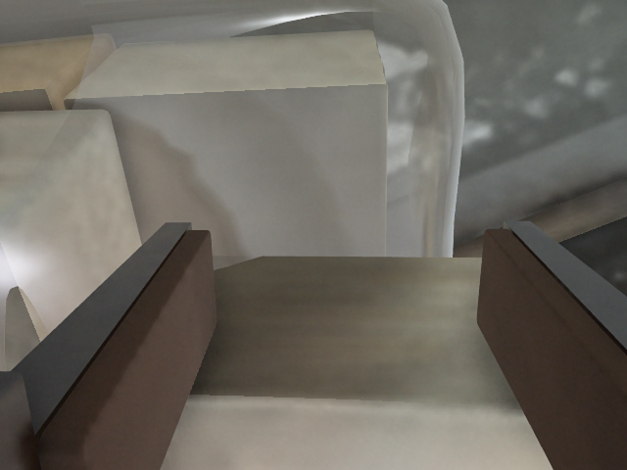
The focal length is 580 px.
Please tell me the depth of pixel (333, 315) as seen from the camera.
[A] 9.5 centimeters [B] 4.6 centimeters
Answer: A
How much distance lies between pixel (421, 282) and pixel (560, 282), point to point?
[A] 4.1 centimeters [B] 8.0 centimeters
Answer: A
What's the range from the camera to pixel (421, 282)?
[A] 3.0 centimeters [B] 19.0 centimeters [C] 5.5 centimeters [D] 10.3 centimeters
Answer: D
